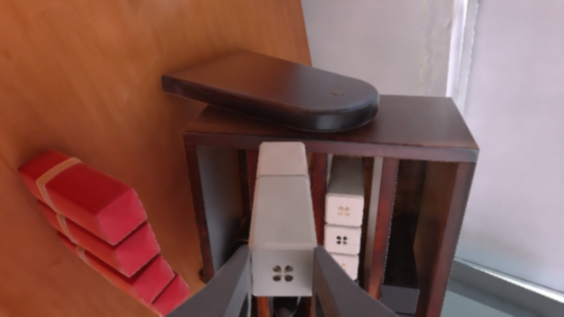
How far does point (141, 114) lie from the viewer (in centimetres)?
26.8

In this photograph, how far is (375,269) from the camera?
0.251m

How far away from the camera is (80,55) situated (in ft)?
0.738

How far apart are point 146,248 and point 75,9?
135mm

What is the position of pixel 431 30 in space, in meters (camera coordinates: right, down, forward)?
(0.125, -0.108, 0.335)

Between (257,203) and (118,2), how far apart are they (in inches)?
6.60

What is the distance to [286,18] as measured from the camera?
1.219 ft

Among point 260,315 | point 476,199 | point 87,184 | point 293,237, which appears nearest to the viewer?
point 293,237

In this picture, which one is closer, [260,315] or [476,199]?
[260,315]

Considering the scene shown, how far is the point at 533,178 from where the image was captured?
0.408m

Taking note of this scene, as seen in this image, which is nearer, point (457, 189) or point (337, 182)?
point (457, 189)

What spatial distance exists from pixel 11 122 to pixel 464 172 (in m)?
0.236

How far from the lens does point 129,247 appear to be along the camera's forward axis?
0.630ft

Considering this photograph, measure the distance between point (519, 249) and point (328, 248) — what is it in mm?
357

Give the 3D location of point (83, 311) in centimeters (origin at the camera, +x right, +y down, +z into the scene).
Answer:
(-13.5, 10.4, 27.1)

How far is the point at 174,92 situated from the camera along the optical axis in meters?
0.270

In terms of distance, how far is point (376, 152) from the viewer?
8.36 inches
